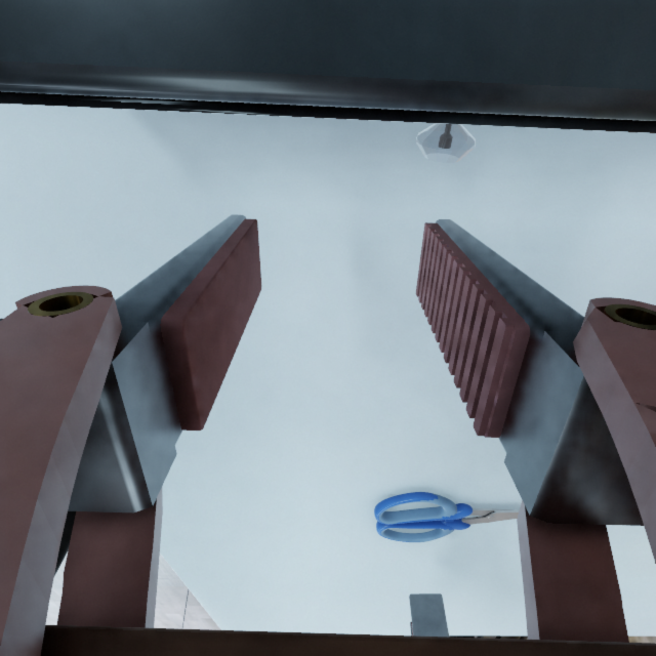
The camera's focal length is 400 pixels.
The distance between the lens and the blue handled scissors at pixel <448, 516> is 312 millimeters.
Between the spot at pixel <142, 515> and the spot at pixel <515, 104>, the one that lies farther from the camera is the spot at pixel <515, 104>.
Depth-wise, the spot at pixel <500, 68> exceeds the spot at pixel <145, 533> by 33 millimeters.
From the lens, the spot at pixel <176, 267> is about 67 millimeters away.
